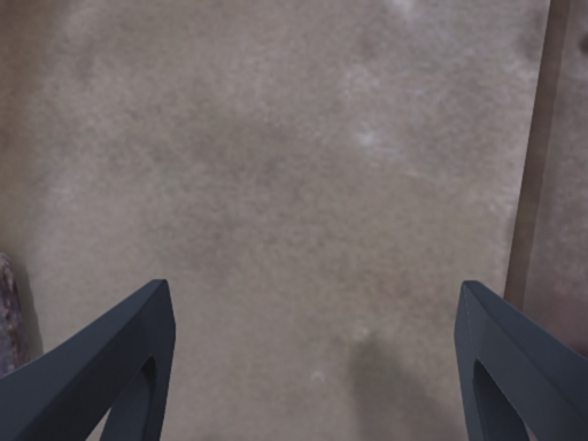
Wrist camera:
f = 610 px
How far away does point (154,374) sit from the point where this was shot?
4.2 inches.
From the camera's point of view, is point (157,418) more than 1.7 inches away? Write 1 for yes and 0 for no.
1
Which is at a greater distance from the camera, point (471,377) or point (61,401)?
Point (471,377).
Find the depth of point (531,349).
3.2 inches.
